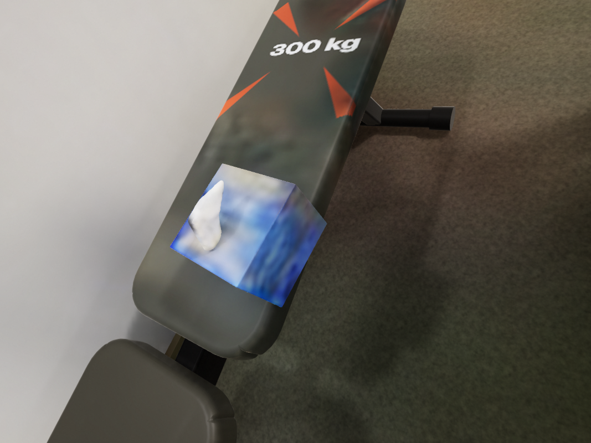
The range from the camera to the surface at <426, 8> is 112.0 cm.
Along the camera's viewing axis, the surface at <581, 51> is 84.4 cm out.
Measured from the camera, the closer of the surface at <422, 277> and the surface at <414, 7> is the surface at <422, 277>.
